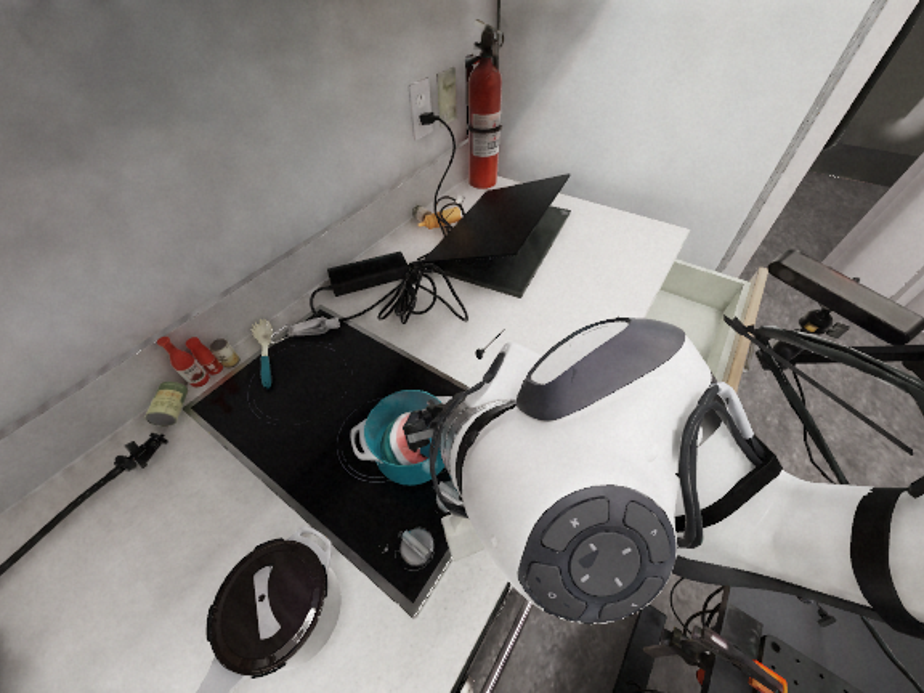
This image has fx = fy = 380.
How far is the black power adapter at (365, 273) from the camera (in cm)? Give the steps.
Actual size ~ 16.6 cm
Endpoints: (330, 283), (407, 263)
Size in pixels = sqrt((407 - 330)**2 + (283 - 263)**2) = 80 px
Depth = focal length * actual size / size in pixels = 380 * 16.6 / 80 = 78.9 cm
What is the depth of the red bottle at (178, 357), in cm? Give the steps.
Actual size ~ 10.9 cm
Endpoints: (159, 338), (205, 384)
Size in pixels = sqrt((205 - 159)**2 + (384 - 338)**2) = 65 px
Depth = focal length * actual size / size in pixels = 380 * 10.9 / 65 = 63.7 cm
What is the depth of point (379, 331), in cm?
72.9
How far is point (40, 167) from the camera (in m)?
0.427
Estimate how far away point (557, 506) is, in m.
0.160
